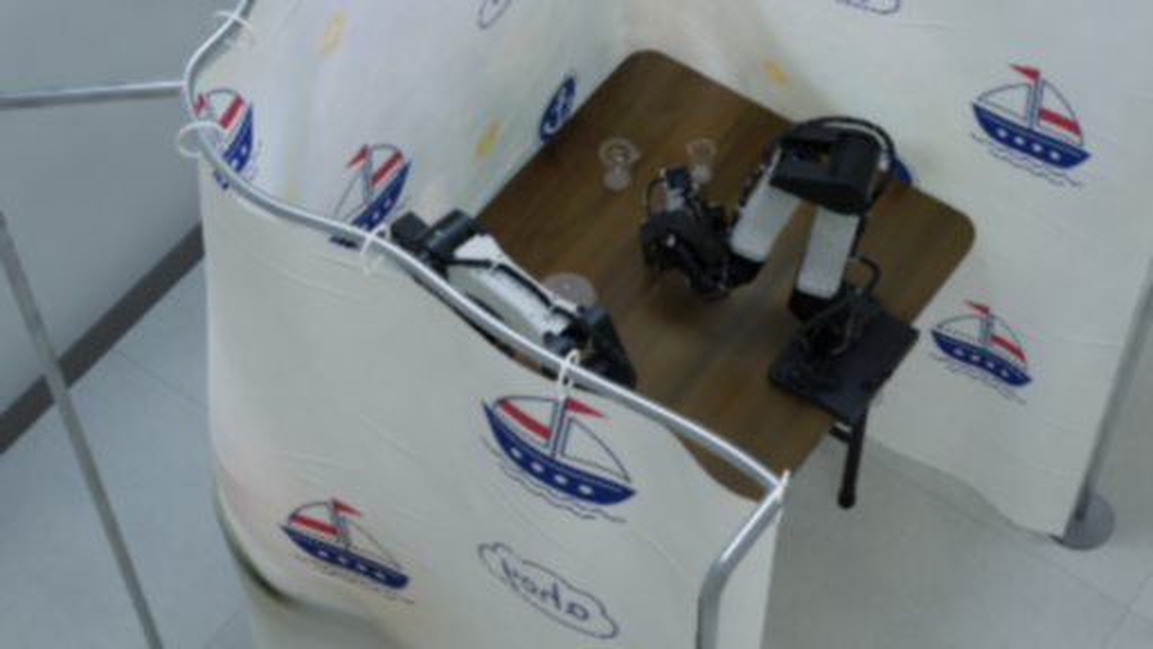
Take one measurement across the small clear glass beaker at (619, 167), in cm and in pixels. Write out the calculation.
Real size: about 7.2 cm
Opposite edges: (619, 139), (619, 188)
Size in pixels = 188 - 139 = 49 px
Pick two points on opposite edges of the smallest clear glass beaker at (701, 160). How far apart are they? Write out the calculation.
Real size: about 6.3 cm
Opposite edges: (701, 139), (701, 182)
Size in pixels = 182 - 139 = 43 px
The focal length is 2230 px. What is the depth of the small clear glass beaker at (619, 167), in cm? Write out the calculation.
Depth = focal length * real size / size in pixels = 2230 * 7.2 / 49 = 327.7 cm
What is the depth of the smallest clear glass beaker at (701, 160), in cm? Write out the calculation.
Depth = focal length * real size / size in pixels = 2230 * 6.3 / 43 = 326.7 cm
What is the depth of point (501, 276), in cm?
262.1
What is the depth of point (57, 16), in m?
3.450
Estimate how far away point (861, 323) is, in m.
3.110
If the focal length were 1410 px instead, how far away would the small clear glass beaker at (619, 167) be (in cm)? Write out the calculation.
Depth = focal length * real size / size in pixels = 1410 * 7.2 / 49 = 207.2 cm
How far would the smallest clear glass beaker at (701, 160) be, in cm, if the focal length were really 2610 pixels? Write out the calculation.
Depth = focal length * real size / size in pixels = 2610 * 6.3 / 43 = 382.4 cm
